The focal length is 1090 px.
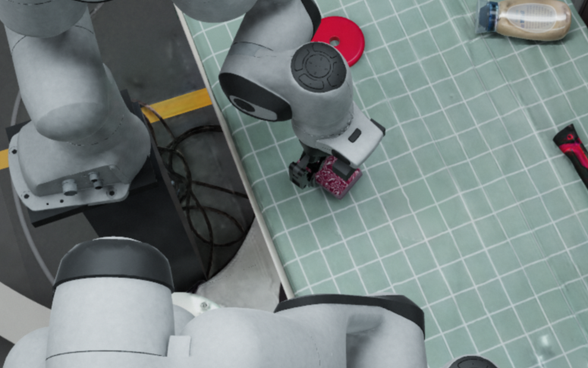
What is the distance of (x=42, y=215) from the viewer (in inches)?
66.66

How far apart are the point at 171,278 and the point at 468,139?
877mm

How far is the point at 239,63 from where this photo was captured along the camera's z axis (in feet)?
4.672

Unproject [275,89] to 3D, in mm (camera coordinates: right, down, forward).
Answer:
(-23, -121, 1411)

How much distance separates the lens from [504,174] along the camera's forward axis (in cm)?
170.4

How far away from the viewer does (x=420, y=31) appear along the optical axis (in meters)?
1.802

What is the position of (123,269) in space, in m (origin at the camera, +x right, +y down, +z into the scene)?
(-0.144, 0.072, 0.919)

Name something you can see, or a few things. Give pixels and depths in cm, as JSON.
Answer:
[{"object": "beige sauce bottle", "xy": [533, 16], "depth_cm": 175.3}]

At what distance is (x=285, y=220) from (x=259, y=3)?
384mm

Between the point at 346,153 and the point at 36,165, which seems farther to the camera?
the point at 36,165

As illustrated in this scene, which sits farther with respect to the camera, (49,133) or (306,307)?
(49,133)

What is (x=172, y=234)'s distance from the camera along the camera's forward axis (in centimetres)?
198.2

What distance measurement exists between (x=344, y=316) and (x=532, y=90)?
793 millimetres

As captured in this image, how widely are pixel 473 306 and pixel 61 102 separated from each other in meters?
0.687

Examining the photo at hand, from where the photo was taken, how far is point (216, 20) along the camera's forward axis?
1.253 metres

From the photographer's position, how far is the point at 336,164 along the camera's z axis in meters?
1.521

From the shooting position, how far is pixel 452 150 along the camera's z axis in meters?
1.724

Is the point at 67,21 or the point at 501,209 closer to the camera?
the point at 67,21
